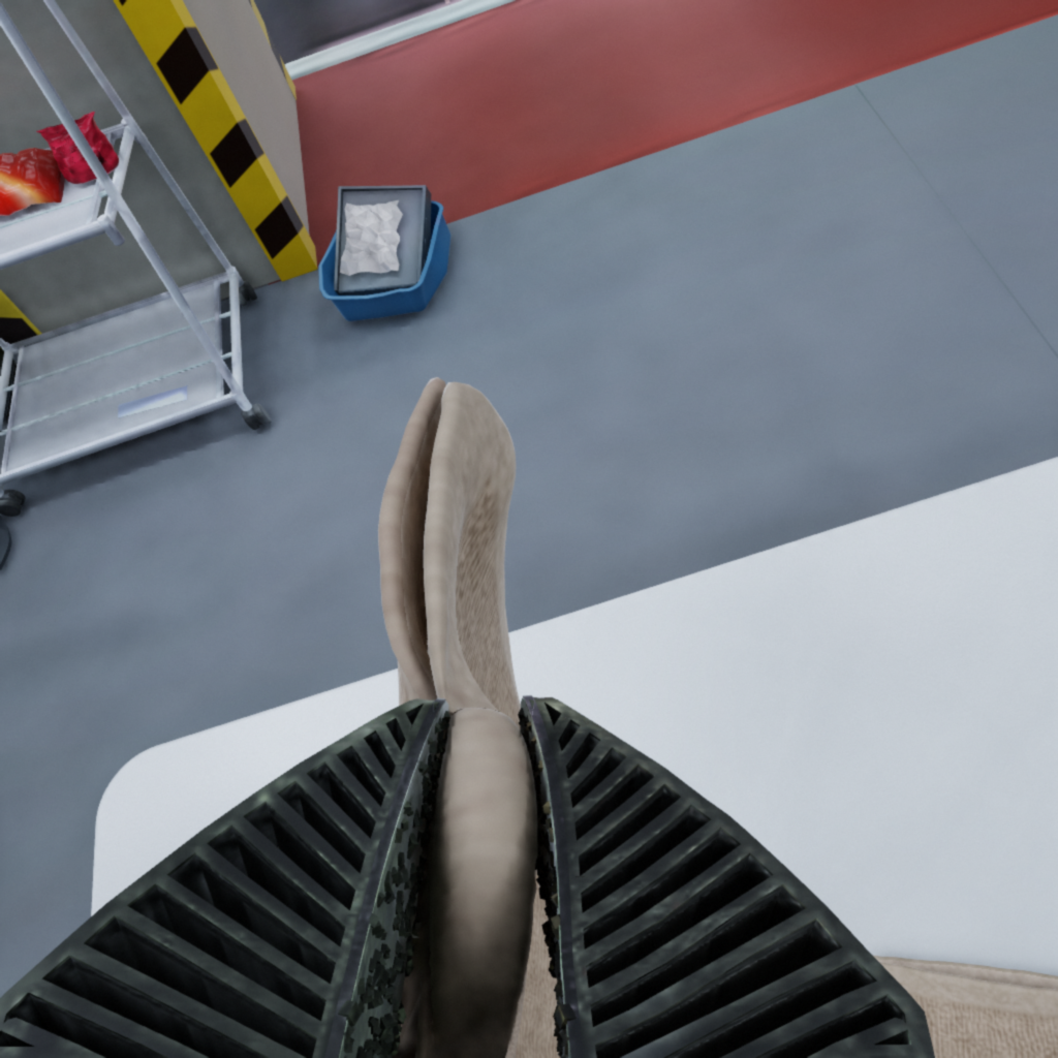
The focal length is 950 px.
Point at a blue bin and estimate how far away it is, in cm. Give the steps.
Position in the image: (378, 247)
Edges: (383, 186), (385, 317)
Apparent span = sqrt((385 - 383)^2 + (317 - 186)^2) = 131 px
Real span: about 27.7 cm
Depth = focal length * real span / apparent span = 950 * 27.7 / 131 = 200.9 cm
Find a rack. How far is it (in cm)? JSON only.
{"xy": [182, 358], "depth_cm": 192.8}
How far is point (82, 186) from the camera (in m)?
1.641
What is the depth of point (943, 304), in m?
1.643
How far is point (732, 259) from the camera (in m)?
1.825
